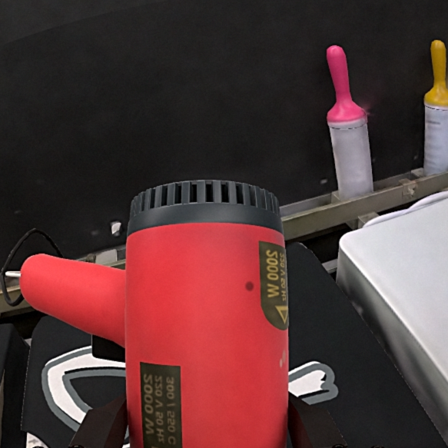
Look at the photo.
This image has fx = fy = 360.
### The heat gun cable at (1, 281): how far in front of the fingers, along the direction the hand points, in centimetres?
11.6 cm

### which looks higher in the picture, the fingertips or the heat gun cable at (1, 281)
the heat gun cable at (1, 281)

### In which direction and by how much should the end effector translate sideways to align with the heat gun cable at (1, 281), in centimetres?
left: 18.2 cm

